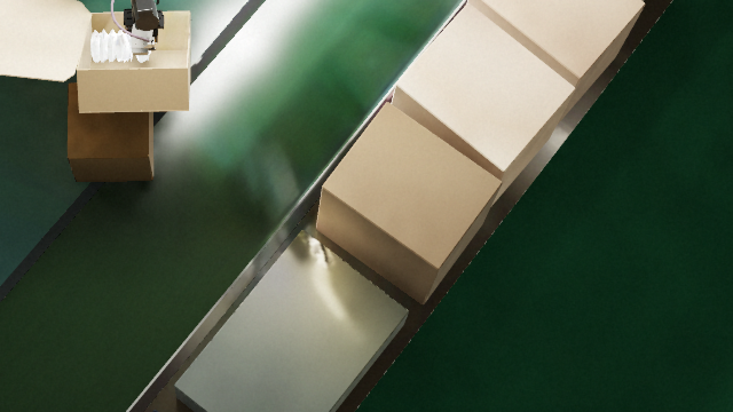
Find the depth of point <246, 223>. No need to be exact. Point <246, 223> has a depth from the camera of 4.6 m.
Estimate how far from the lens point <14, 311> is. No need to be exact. In this image, the depth of point <14, 311> is roughly 4.5 m.
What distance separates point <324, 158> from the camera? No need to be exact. The camera is separated from point <324, 158> by 4.7 m.
